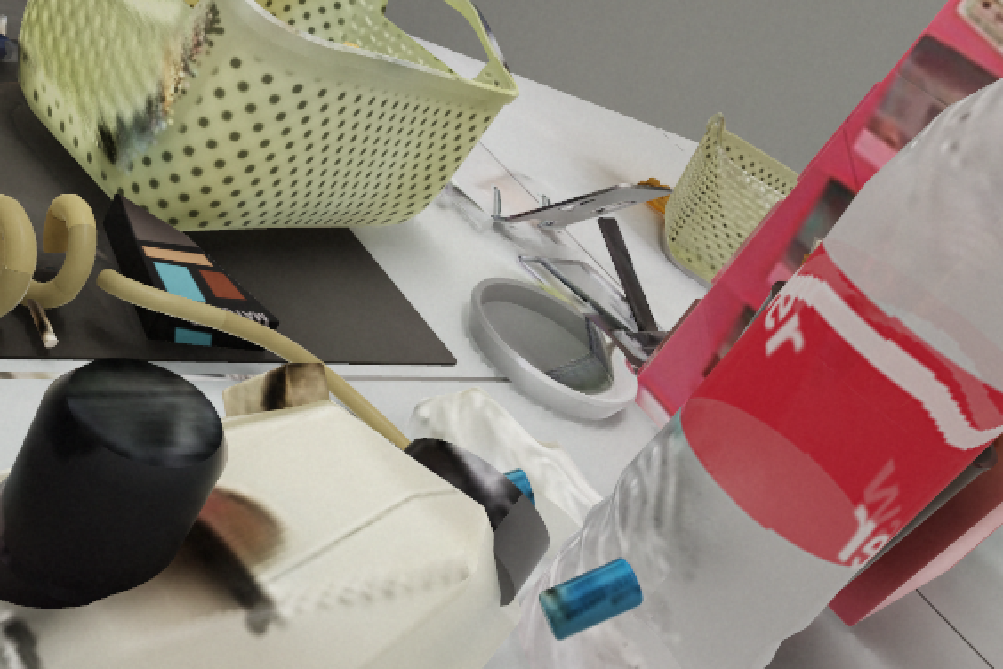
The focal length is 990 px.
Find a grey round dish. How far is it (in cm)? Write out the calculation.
Position in the image: (537, 335)
Endpoints: (471, 297), (630, 403)
Size in the image = sqrt((630 - 471)**2 + (403 - 297)**2) = 191 px
Physical size ~ 7.9 cm
Distance = focal length * physical size / size in the image = 990 * 7.9 / 191 = 40.9 cm
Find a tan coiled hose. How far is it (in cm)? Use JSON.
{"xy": [15, 283], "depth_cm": 24.6}
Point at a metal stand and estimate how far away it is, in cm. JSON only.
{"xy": [559, 219], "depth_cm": 54.2}
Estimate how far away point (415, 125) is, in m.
0.369
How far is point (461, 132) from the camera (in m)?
0.398
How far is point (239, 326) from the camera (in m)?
0.290
